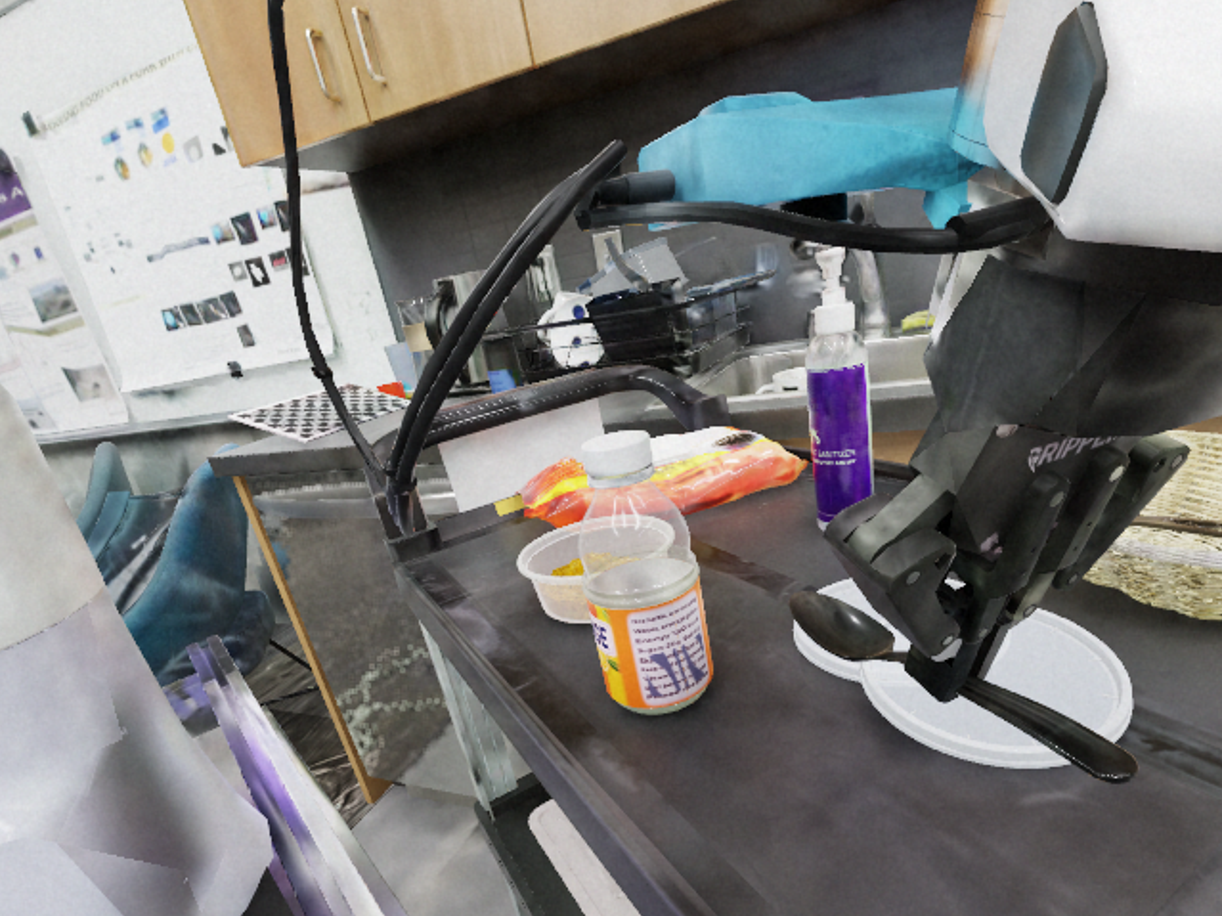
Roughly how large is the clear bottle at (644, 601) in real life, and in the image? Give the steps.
True span ≈ 12.9 cm
Opposite edges: (621, 474), (665, 712)
Span in pixels = sqrt((665 - 621)^2 + (712 - 474)^2) = 242 px
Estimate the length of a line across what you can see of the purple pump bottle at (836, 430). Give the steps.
True span ≈ 4.5 cm
Opposite edges: (811, 432), (871, 429)
Span in pixels = sqrt((871 - 811)^2 + (432 - 429)^2) = 60 px
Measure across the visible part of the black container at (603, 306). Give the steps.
True span ≈ 17.0 cm
Opposite edges: (587, 310), (682, 288)
Span in pixels = sqrt((682 - 587)^2 + (310 - 288)^2) = 98 px
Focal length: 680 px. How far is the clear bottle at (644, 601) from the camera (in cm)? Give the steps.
Distance = focal length * true span / span in pixels = 680 * 12.9 / 242 = 36.2 cm
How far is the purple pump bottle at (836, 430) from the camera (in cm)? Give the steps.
Distance = focal length * true span / span in pixels = 680 * 4.5 / 60 = 51.0 cm
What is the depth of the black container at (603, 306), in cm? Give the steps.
Distance = focal length * true span / span in pixels = 680 * 17.0 / 98 = 118.0 cm
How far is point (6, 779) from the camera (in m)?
0.222
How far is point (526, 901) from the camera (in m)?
0.664
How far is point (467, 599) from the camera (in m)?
0.559
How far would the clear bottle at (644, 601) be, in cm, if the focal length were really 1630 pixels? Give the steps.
Distance = focal length * true span / span in pixels = 1630 * 12.9 / 242 = 86.9 cm
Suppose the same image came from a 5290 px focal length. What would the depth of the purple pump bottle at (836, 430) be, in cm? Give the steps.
Distance = focal length * true span / span in pixels = 5290 * 4.5 / 60 = 396.8 cm
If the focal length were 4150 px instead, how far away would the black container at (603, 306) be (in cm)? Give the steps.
Distance = focal length * true span / span in pixels = 4150 * 17.0 / 98 = 719.9 cm
